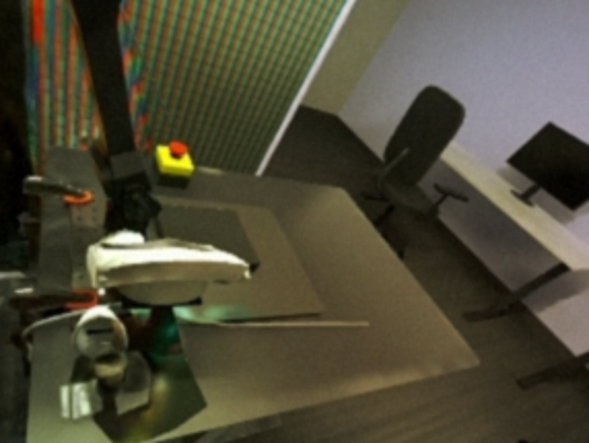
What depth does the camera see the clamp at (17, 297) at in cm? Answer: 33.0 cm
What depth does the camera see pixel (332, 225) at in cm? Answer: 97.0 cm
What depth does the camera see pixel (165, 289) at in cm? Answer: 31.2 cm
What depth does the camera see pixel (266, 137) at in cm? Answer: 151.2 cm
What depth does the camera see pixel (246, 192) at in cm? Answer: 86.9 cm
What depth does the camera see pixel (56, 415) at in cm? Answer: 30.5 cm
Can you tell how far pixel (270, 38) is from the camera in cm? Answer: 122.0 cm
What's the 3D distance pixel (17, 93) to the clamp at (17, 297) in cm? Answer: 76.5 cm
